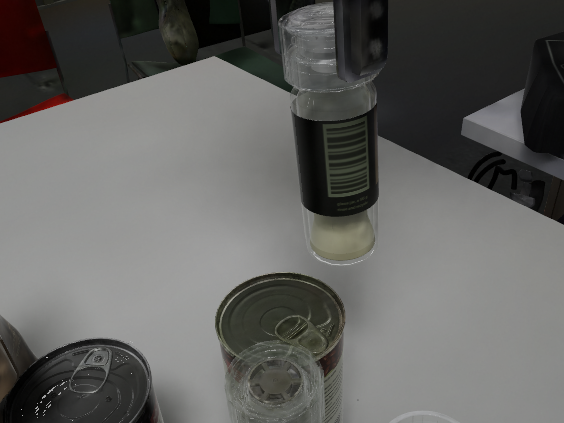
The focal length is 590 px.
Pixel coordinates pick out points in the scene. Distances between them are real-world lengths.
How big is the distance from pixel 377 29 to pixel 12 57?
153.5cm

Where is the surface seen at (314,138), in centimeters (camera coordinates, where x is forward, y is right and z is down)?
(28.4, 1.6, -3.5)

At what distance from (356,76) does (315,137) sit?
3.9 cm

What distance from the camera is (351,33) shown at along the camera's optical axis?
245mm

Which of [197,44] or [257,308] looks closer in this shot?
[257,308]

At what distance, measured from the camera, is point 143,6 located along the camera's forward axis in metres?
1.701

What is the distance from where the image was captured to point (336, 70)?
0.258 metres

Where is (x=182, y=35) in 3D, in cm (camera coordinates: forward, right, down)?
(154.7, -26.3, -46.5)

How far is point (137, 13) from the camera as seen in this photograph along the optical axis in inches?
66.98

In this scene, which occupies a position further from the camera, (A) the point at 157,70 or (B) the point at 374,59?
(A) the point at 157,70

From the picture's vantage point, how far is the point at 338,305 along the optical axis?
13.55 inches

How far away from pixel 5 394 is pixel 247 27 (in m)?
1.719

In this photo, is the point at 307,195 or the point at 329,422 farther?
the point at 329,422

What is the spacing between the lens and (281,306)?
1.142 ft

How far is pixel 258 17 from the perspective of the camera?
1.834 m

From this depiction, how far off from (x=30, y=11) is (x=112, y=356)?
1.435 m

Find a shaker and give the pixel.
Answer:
[277,415]

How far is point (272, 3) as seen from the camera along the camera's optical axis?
11.13 inches
